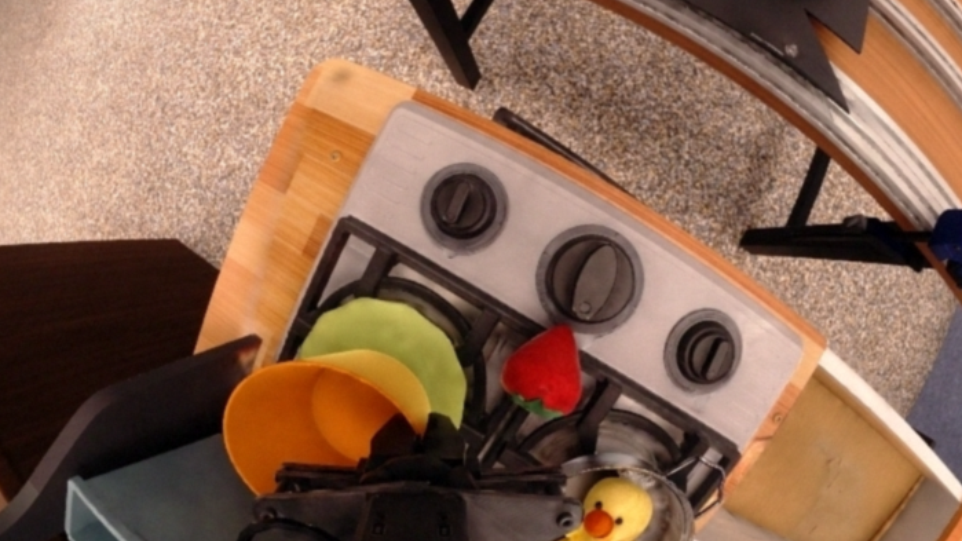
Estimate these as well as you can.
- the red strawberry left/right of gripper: right
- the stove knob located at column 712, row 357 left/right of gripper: right
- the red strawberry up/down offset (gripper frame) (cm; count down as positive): -2
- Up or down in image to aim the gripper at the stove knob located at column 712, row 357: up
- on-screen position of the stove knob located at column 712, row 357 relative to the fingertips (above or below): above
